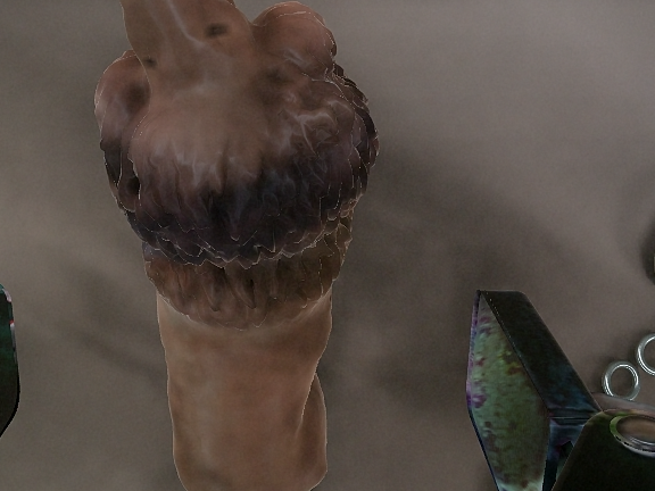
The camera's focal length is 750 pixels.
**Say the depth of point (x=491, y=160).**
Looking through the camera, point (x=491, y=160) is about 155 millimeters away.

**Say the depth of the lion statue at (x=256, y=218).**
Looking through the camera, the lion statue at (x=256, y=218) is about 79 millimeters away.

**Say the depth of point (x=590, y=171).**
Looking through the camera, point (x=590, y=171) is about 156 millimeters away.

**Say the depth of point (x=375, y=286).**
Looking through the camera, point (x=375, y=286) is about 164 millimeters away.

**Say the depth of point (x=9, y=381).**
Looking through the camera, point (x=9, y=381) is about 118 millimeters away.

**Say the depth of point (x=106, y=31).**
Looking through the camera, point (x=106, y=31) is about 143 millimeters away.

